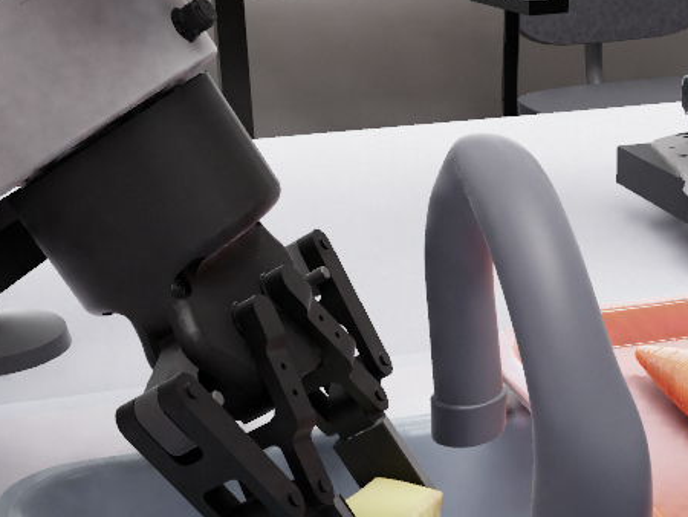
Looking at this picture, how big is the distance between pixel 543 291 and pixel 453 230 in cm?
7.3

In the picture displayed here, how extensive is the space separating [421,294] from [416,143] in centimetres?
36.8

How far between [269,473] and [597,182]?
1.820 ft

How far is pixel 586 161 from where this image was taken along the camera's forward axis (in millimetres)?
981

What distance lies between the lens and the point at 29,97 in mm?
402

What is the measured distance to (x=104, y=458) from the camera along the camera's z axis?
522 millimetres

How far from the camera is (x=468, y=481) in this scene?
0.544 metres

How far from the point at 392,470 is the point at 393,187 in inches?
18.22

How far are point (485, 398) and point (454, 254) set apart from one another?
1.95 inches

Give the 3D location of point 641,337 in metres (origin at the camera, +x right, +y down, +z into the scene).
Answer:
(0.129, 0.034, 0.599)

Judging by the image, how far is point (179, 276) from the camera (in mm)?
426

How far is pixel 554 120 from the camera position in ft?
3.693

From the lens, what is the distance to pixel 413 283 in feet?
2.403

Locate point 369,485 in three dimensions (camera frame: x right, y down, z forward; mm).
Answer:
(9, 80, 487)

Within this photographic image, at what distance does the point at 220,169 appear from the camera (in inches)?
16.70

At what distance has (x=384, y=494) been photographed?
0.481 m

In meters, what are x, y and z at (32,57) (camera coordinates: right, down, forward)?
(-0.087, -0.056, 0.400)
